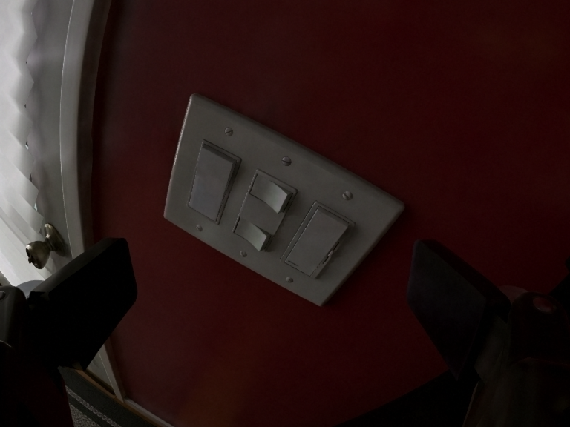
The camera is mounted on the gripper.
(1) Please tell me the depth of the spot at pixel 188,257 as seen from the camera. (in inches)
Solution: Around 11.3 in.
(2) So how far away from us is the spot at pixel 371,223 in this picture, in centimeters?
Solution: That's 19.7 cm.
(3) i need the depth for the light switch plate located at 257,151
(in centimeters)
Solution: 19.7 cm, roughly.
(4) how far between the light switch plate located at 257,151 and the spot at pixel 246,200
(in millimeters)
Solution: 40 mm
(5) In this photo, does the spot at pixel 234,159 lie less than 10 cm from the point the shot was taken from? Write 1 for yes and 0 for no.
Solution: 0
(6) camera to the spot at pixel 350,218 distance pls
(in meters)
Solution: The camera is 0.200 m from the spot at pixel 350,218.
